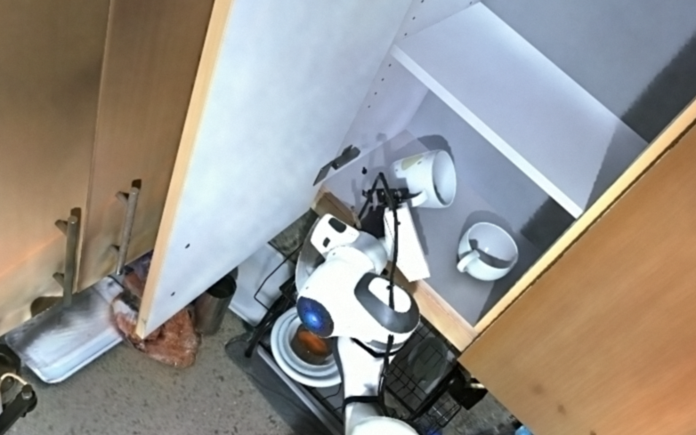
### how far away is the white mug located at (431, 173) from the camera in this shot
A: 0.66 m
B: 1.28 m
B

### how far away is the open cupboard door located at (267, 29) from the camera in this shot
A: 0.73 m
B: 1.29 m
C: 0.42 m
A

### how far away is the point at (355, 185) from the camera in this shot
A: 9.44 m
B: 1.37 m
C: 2.61 m
D: 4.97 m
B

